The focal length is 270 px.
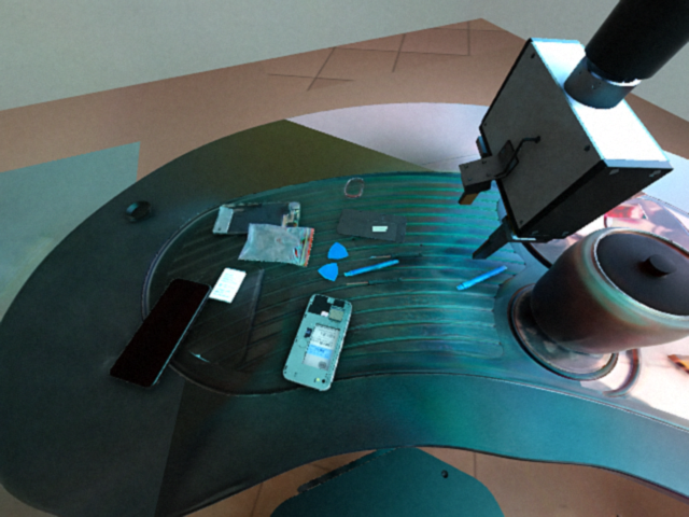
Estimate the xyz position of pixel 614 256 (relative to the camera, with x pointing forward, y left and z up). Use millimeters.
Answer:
(259, -262, 2)

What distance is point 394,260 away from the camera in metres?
0.403

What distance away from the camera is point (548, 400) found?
11.75 inches

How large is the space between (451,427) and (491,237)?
0.681 feet

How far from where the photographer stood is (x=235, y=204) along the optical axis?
0.478 meters

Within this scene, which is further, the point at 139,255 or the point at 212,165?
the point at 212,165

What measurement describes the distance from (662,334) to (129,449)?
53.0cm

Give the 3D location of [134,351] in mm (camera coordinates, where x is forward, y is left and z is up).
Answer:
(337, 266, -118)

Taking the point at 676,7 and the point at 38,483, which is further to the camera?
the point at 38,483

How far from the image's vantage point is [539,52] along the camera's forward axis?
20.8cm

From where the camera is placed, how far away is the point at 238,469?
275mm

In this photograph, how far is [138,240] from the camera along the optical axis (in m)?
0.447

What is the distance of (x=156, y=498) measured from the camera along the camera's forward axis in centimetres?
26.5

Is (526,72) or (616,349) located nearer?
(526,72)

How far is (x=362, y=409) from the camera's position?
0.300 metres

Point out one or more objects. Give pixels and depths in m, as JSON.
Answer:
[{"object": "black phone", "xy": [140, 360], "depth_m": 0.330}, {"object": "clear zip bag", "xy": [291, 241], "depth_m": 0.424}, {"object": "silver open phone", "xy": [327, 337], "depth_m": 0.339}, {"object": "grey back cover", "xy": [363, 224], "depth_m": 0.445}, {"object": "dark lidded container", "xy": [576, 283], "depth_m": 0.265}]

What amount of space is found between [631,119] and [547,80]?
60mm
